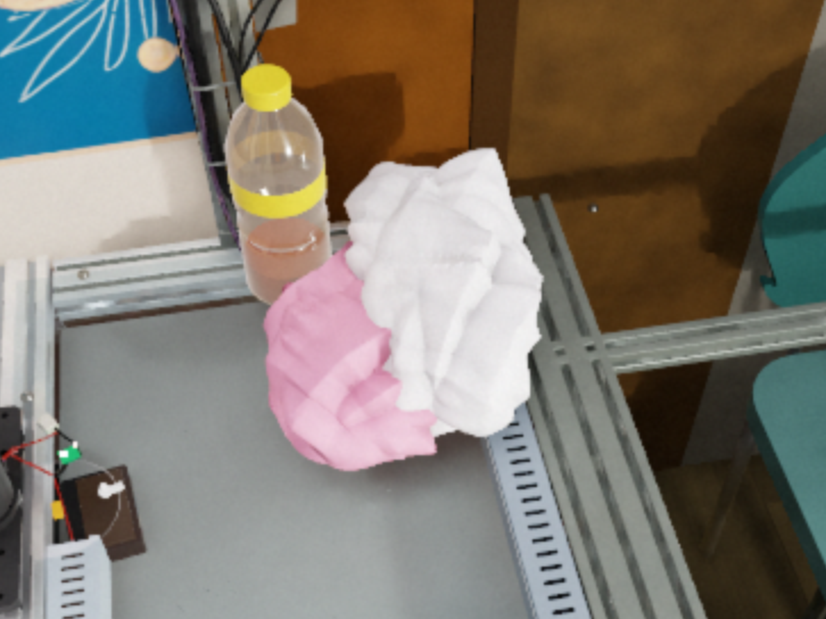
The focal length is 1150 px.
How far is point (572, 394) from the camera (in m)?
1.068
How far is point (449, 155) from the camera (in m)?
1.313
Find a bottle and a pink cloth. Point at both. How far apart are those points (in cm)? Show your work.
Bottle: pixel (269, 133), depth ≈ 94.7 cm
Pink cloth: pixel (324, 424), depth ≈ 97.8 cm
Difference across the image ≈ 24.4 cm
Depth difference = 97.8 - 94.7 = 3.1 cm
Total distance = √(difference across the image² + depth difference²) = √(24.4² + 3.1²) = 24.6 cm
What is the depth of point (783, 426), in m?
1.447
